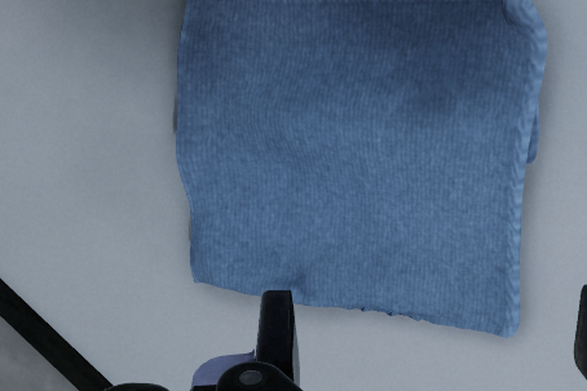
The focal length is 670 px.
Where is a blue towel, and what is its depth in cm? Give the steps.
Pixel: (411, 149)
Opposite edges: (177, 126), (533, 159)
Apparent size = sqrt((533 - 177)^2 + (159 - 126)^2) = 358 px
Physical size: about 15.1 cm
Distance = focal length * physical size / apparent size = 670 * 15.1 / 358 = 28.3 cm
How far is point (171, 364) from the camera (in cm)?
36.9
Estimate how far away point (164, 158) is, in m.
0.33
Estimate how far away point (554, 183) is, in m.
0.28
